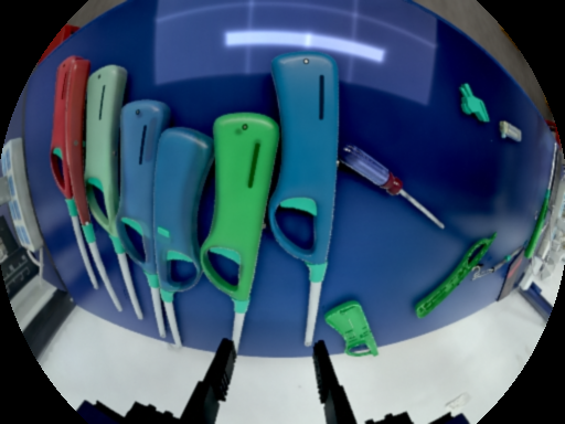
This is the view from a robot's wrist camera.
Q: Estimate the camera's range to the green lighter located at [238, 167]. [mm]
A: Approximately 108 millimeters.
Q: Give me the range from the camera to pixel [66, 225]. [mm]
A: Approximately 137 millimeters.
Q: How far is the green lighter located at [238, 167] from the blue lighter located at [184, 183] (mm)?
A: Approximately 36 millimeters.
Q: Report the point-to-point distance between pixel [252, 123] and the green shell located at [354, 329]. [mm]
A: Approximately 229 millimeters.
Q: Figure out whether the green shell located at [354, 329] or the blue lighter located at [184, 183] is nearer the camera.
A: The blue lighter.
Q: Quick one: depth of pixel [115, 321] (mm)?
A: Approximately 199 millimeters.
